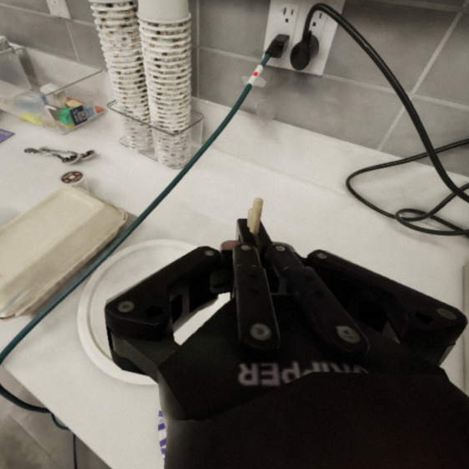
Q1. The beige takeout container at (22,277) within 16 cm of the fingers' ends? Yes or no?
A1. no

